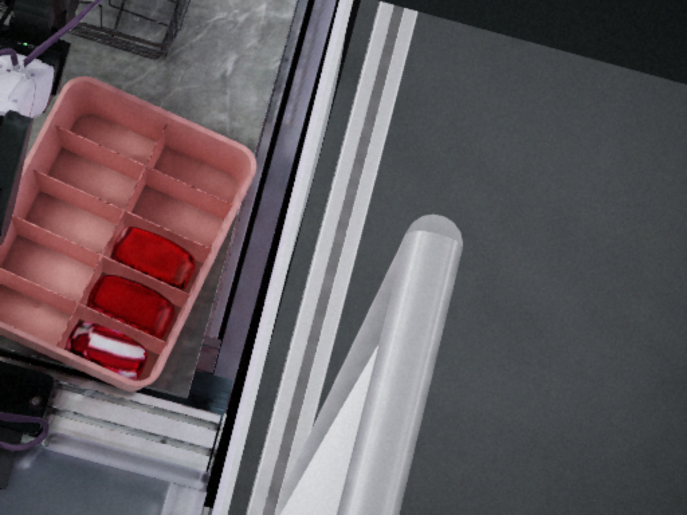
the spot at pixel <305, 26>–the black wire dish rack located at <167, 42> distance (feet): 1
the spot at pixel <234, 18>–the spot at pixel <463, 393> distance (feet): 3
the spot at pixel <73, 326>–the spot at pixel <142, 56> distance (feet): 1
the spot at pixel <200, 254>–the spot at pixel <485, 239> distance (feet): 3
